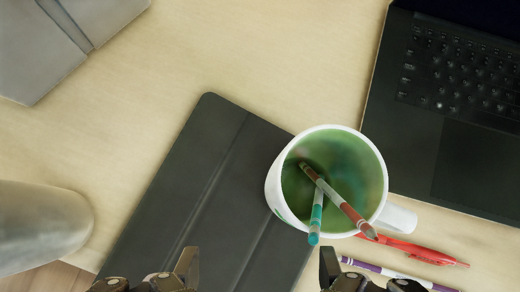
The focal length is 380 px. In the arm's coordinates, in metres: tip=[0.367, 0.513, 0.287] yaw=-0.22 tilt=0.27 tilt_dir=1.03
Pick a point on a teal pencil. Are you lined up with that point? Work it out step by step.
Teal pencil: pixel (314, 238)
Going straight down, the gripper lands at: (241, 234)
Offset right in the picture: about 0.039 m
Offset up in the picture: about 0.010 m
Picture right, in the arm's axes = (cos(yaw), sin(yaw)) = (cos(-0.22), sin(-0.22)) = (0.976, -0.218)
Picture up, in the arm's axes = (-sin(yaw), cos(yaw)) = (0.218, 0.976)
Move = offset right * picture right + offset up * picture up = 0.039 * (0.976, -0.218) + 0.010 * (0.218, 0.976) = (0.040, 0.001) m
Goal = tip + move = (0.367, 0.513) + (0.040, 0.001) = (0.407, 0.514) m
Length of the move = sqrt(0.040^2 + 0.001^2) = 0.040 m
Lined up (within 0.02 m)? 0.040 >= 0.02, so no
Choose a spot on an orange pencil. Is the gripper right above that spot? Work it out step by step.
Orange pencil: pixel (322, 185)
Going straight down, the gripper lands at: (241, 234)
Offset right in the picture: about 0.069 m
Offset up in the picture: about 0.050 m
Picture right, in the arm's axes = (cos(yaw), sin(yaw)) = (cos(-0.22), sin(-0.22)) = (0.976, -0.218)
Picture up, in the arm's axes = (-sin(yaw), cos(yaw)) = (0.218, 0.976)
Move = offset right * picture right + offset up * picture up = 0.069 * (0.976, -0.218) + 0.050 * (0.218, 0.976) = (0.078, 0.034) m
Goal = tip + move = (0.367, 0.513) + (0.078, 0.034) = (0.445, 0.547) m
Length of the move = sqrt(0.078^2 + 0.034^2) = 0.085 m
Lined up (within 0.02 m)? 0.085 >= 0.02, so no
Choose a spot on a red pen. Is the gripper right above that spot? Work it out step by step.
Red pen: pixel (409, 247)
Going straight down, the gripper lands at: (241, 234)
Offset right in the picture: about 0.191 m
Offset up in the picture: about -0.015 m
Picture right, in the arm's axes = (cos(yaw), sin(yaw)) = (cos(-0.22), sin(-0.22)) = (0.976, -0.218)
Picture up, in the arm's axes = (-sin(yaw), cos(yaw)) = (0.218, 0.976)
Move = offset right * picture right + offset up * picture up = 0.191 * (0.976, -0.218) + (-0.015) * (0.218, 0.976) = (0.183, -0.056) m
Goal = tip + move = (0.367, 0.513) + (0.183, -0.056) = (0.550, 0.457) m
Length of the move = sqrt(0.183^2 + (-0.056)^2) = 0.191 m
Lined up (within 0.02 m)? 0.191 >= 0.02, so no
